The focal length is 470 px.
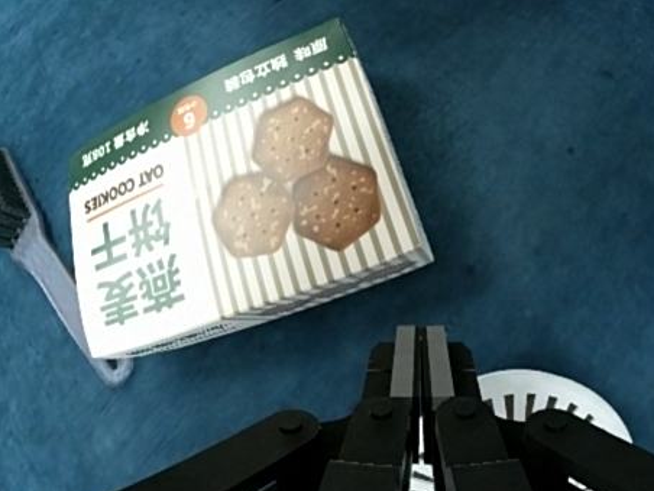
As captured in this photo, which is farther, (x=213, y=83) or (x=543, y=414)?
(x=213, y=83)

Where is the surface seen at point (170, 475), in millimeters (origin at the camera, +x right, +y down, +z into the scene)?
(-31, 43, 80)

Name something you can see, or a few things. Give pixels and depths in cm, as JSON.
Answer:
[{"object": "cookie box", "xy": [193, 251], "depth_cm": 18.0}, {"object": "brush", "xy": [5, 197], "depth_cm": 24.5}]

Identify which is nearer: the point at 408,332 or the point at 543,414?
the point at 543,414

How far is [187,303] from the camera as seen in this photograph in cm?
17.7

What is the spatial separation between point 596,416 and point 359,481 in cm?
11.5

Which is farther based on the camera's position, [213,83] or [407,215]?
[213,83]

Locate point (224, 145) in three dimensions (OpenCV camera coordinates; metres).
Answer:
(-0.041, -0.038, 0.183)

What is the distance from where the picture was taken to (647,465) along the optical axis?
0.219 ft

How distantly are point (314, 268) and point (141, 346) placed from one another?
83 millimetres

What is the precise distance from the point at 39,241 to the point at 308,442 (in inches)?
9.60

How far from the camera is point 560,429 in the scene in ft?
0.266

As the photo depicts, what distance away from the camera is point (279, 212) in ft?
0.559

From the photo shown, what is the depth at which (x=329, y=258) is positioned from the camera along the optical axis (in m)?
0.162

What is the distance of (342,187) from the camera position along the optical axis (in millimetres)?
165

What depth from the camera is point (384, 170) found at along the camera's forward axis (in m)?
0.161

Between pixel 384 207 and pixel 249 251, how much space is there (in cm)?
5.1

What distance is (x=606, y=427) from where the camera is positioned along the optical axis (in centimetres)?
14.0
